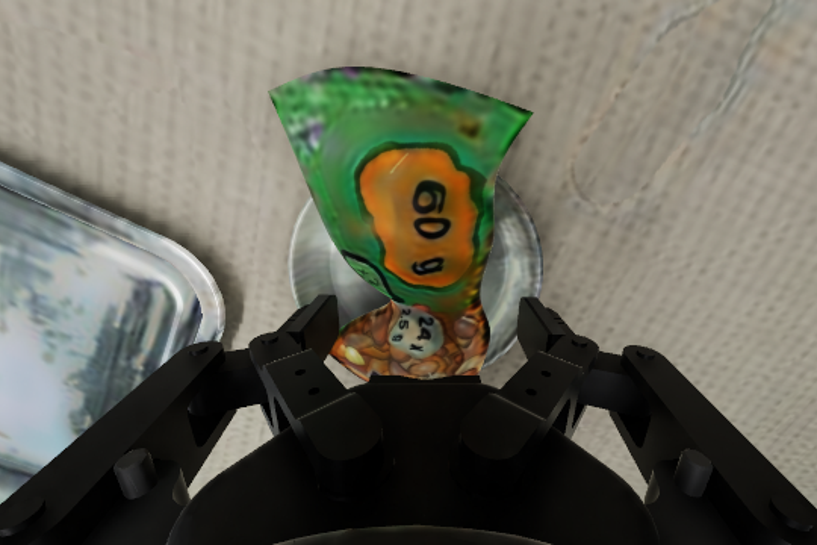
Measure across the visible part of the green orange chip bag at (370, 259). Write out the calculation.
Actual size ≈ 15.0 cm
Opposite edges: (349, 371), (406, 72)
Size in the image = √((406 − 349)² + (371 − 72)²) = 304 px
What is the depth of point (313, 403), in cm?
6.7
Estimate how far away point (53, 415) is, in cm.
22.0
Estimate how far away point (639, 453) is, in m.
0.087
